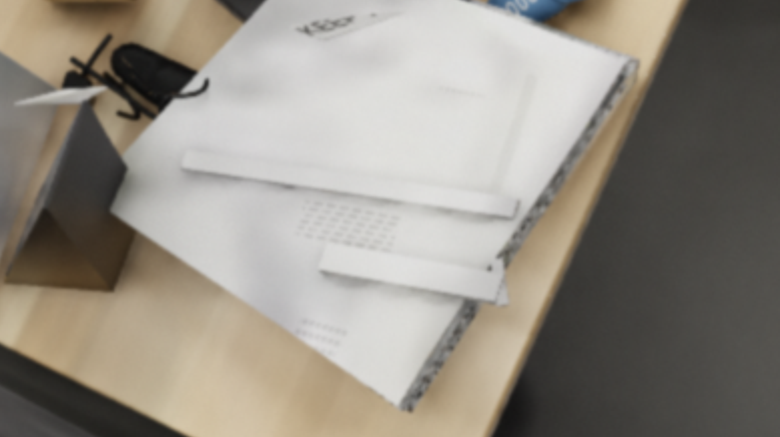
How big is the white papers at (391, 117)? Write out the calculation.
True size ≈ 23.5 cm
Edges: (258, 312), (471, 2)
Size in pixels = √((471 - 258)² + (312 - 2)²) = 376 px
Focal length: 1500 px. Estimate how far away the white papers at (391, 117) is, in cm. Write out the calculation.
Distance = focal length × true size / size in pixels = 1500 × 23.5 / 376 = 93.8 cm
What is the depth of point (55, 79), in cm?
102.4
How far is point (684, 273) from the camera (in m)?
1.99
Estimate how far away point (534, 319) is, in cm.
96.0
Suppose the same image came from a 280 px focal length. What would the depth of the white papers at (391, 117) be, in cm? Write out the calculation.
Distance = focal length × true size / size in pixels = 280 × 23.5 / 376 = 17.5 cm
